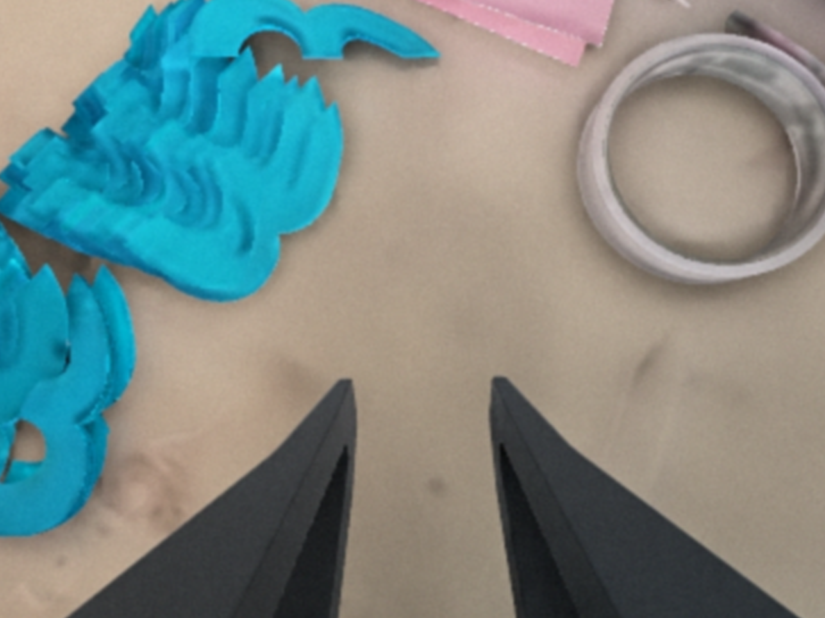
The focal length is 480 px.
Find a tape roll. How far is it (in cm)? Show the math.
Location: (760, 60)
Edge pixels: (713, 34), (713, 284)
Apparent span = 284 - 34 = 250 px
True span ~ 9.4 cm
Distance = focal length * true span / apparent span = 480 * 9.4 / 250 = 18.0 cm
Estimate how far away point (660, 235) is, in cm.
18.9
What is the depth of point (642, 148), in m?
0.19
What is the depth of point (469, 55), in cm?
20.0
